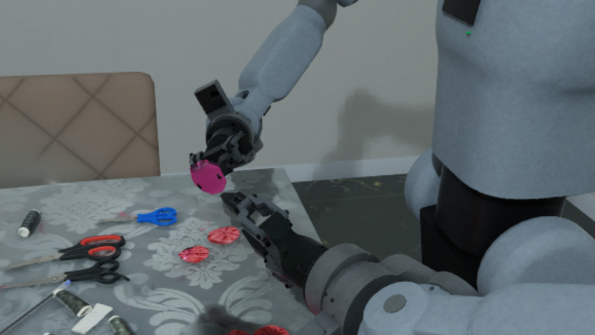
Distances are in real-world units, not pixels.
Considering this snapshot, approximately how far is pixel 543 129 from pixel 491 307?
0.947 ft

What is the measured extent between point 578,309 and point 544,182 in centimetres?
32.2

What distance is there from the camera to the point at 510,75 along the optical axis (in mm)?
614

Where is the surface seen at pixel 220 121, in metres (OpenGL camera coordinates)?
(-0.118, 0.071, -0.939)

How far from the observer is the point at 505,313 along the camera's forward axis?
408 mm

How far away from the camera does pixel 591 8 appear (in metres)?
0.556

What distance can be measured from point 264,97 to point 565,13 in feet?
1.838

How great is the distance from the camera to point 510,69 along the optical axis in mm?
610

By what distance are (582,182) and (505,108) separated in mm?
143

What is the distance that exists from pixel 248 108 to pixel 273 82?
64 millimetres

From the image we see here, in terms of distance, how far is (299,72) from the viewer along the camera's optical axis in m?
1.063

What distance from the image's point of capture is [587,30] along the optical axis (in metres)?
0.567

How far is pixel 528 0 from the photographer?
1.889 feet

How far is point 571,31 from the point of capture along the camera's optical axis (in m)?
0.569

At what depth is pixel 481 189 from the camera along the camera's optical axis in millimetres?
694

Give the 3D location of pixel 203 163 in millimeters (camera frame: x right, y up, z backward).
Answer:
(-117, 5, -756)

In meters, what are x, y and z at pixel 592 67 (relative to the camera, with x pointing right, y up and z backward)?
(0.281, 0.096, -0.591)
